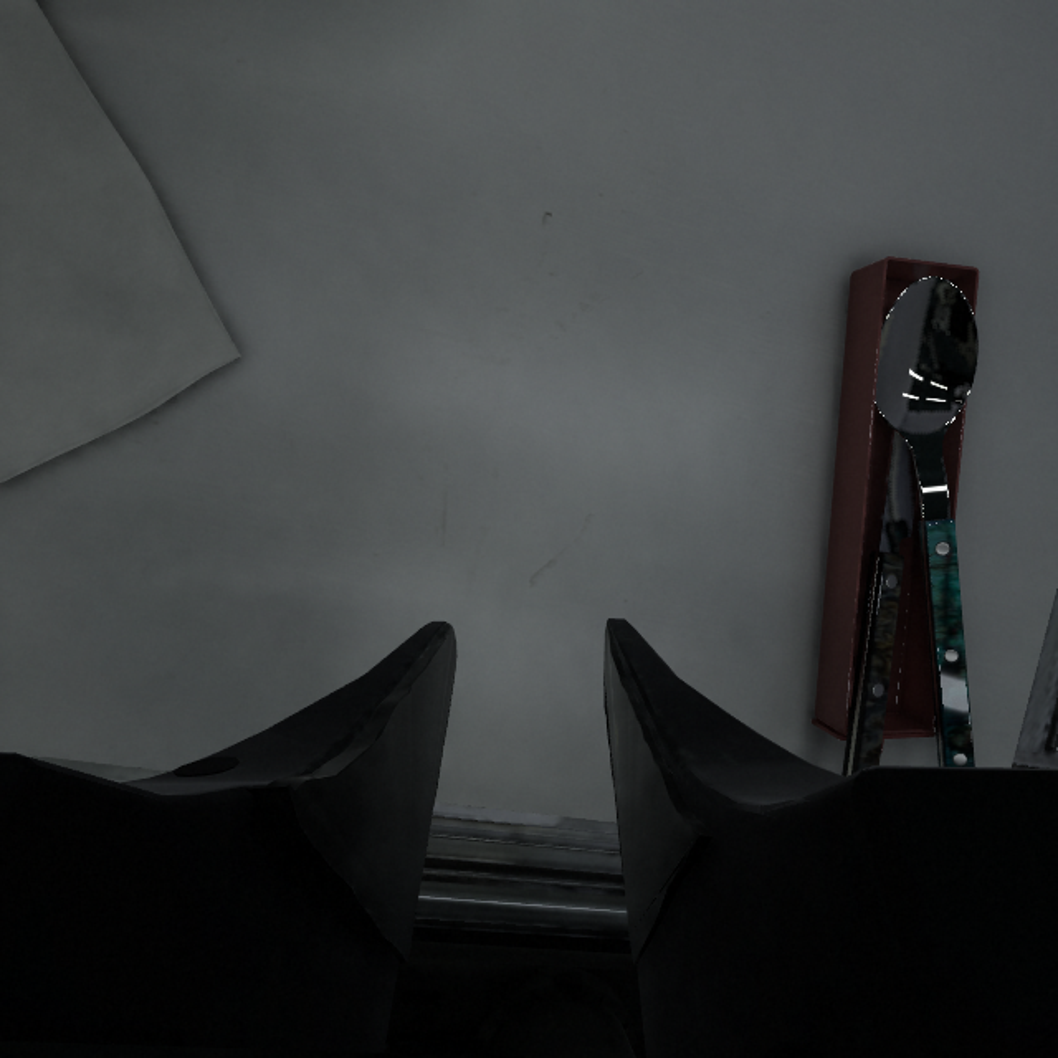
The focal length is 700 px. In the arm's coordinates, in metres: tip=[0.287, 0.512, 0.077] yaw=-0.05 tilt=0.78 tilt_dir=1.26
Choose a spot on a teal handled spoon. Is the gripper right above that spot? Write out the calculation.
Teal handled spoon: pixel (934, 341)
Spot straight below the gripper: (454, 538)
Offset right in the picture ≈ 0.202 m
Offset up in the picture ≈ 0.079 m
Picture right, in the arm's axes = (cos(yaw), sin(yaw)) = (cos(-0.05), sin(-0.05)) = (0.999, -0.050)
Picture up, in the arm's axes = (-sin(yaw), cos(yaw)) = (0.050, 0.999)
Move = offset right × picture right + offset up × picture up = 0.202 × (0.999, -0.050) + 0.079 × (0.050, 0.999) = (0.206, 0.069) m
Target = tip + move = (0.287, 0.512) + (0.206, 0.069) = (0.493, 0.581) m
Distance to move = √(0.206² + 0.069²) = 0.217 m
Lined up (within 0.02 m)? 0.217 ≥ 0.02, so no
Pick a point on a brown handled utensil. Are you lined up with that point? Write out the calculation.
Brown handled utensil: pixel (868, 693)
Spot straight below the gripper: (454, 538)
Offset right in the picture ≈ 0.171 m
Offset up in the picture ≈ -0.069 m
Picture right, in the arm's axes = (cos(yaw), sin(yaw)) = (cos(-0.05), sin(-0.05)) = (0.999, -0.050)
Picture up, in the arm's axes = (-sin(yaw), cos(yaw)) = (0.050, 0.999)
Move = offset right × picture right + offset up × picture up = 0.171 × (0.999, -0.050) + (-0.069) × (0.050, 0.999) = (0.167, -0.077) m
Target = tip + move = (0.287, 0.512) + (0.167, -0.077) = (0.454, 0.435) m
Distance to move = √(0.167² + (-0.077)²) = 0.184 m
Lined up (within 0.02 m)? 0.184 ≥ 0.02, so no
